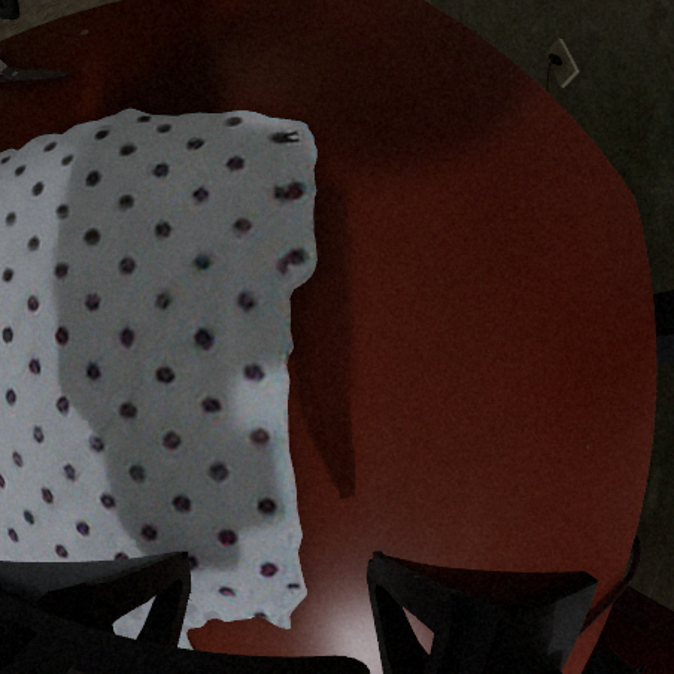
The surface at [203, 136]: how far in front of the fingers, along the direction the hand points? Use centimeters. roughly 1.7 centimeters
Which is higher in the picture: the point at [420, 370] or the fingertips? the point at [420, 370]
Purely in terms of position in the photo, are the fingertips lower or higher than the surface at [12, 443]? lower
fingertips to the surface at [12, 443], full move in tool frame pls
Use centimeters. 11.7 centimeters to the left, 3.3 centimeters up, 1.4 centimeters forward
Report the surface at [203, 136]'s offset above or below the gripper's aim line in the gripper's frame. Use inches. 6.5 inches up
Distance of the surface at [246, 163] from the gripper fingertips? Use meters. roughly 0.152 meters
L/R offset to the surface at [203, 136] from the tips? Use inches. 1.3 inches to the left
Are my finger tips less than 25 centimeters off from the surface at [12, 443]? yes
